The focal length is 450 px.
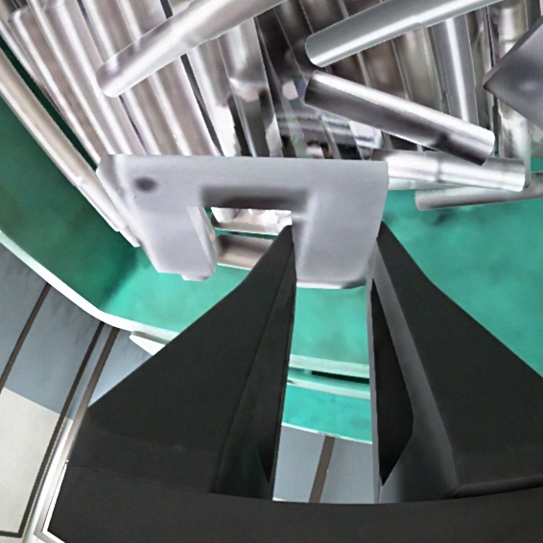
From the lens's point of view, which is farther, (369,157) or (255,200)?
(369,157)

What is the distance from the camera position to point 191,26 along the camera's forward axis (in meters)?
0.089

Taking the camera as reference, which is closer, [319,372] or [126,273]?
[319,372]

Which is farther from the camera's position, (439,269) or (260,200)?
(439,269)

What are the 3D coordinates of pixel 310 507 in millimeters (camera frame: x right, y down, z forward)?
(3, 25, 43)

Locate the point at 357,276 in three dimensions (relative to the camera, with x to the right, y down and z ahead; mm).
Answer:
(23, 2, 117)

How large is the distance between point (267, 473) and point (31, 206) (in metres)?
0.160

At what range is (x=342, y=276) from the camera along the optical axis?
0.386 ft

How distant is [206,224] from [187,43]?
0.106 metres

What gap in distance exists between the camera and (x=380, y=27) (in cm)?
9.5

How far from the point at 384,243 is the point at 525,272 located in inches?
3.62

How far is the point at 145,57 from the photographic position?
97mm

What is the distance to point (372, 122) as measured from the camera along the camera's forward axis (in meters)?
0.123

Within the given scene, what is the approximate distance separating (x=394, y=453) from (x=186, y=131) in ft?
0.359

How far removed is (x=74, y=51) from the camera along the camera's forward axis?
11.4 centimetres

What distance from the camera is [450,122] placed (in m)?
0.118

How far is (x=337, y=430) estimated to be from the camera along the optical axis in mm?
366

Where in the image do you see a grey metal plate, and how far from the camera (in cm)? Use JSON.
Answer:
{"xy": [309, 189], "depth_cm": 8.4}
